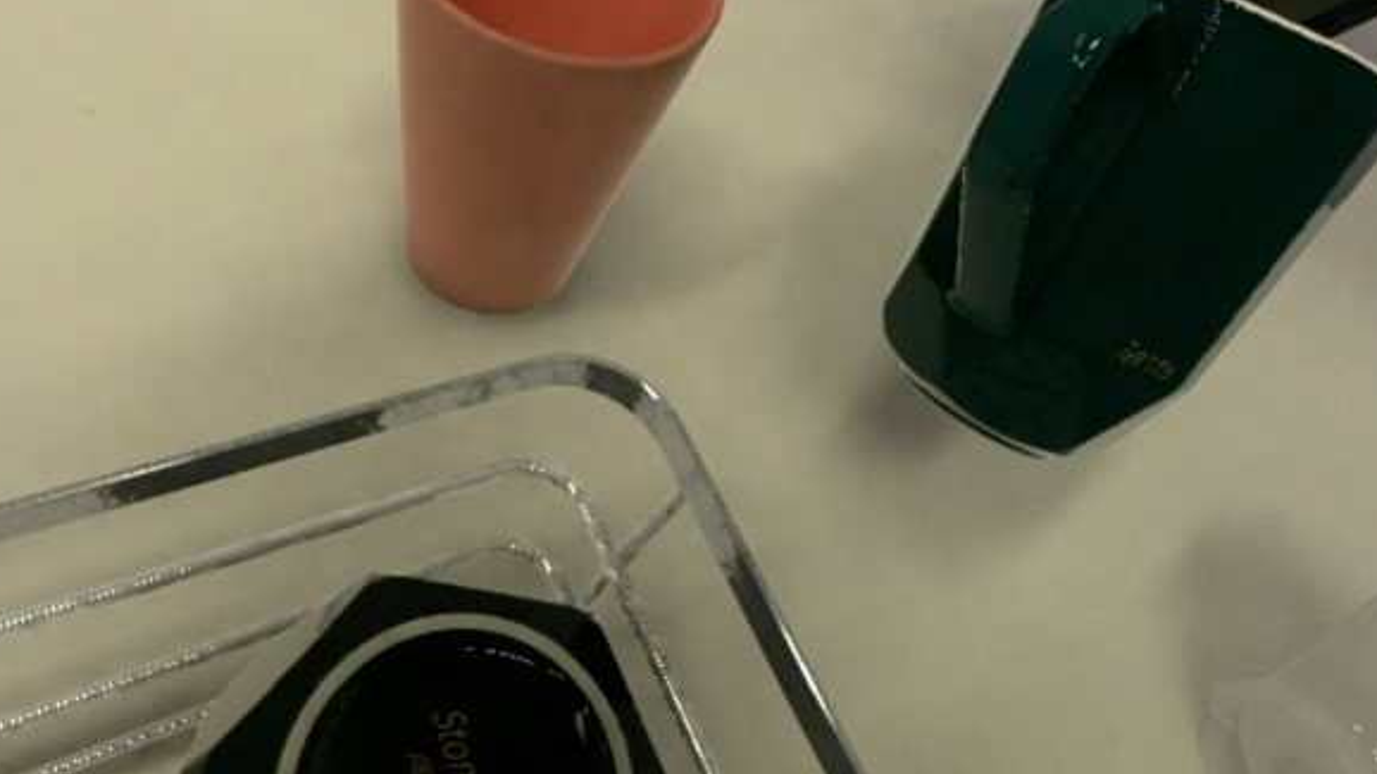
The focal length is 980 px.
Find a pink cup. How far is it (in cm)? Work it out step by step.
Position in the image: (506, 141)
Opposite edges: (398, 87), (683, 78)
Size in pixels = sqrt((683 - 398)^2 + (87 - 78)^2) = 285 px
Actual size: about 7.9 cm
Depth = focal length * actual size / size in pixels = 980 * 7.9 / 285 = 27.2 cm
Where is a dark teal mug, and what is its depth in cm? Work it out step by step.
Position in the image: (1032, 267)
Opposite edges: (1019, 452), (1253, 5)
Size in pixels = sqrt((1253 - 1019)^2 + (452 - 5)^2) = 505 px
Actual size: about 11.1 cm
Depth = focal length * actual size / size in pixels = 980 * 11.1 / 505 = 21.5 cm
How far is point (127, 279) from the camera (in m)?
0.311
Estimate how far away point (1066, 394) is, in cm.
23.1
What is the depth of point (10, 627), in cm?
17.2
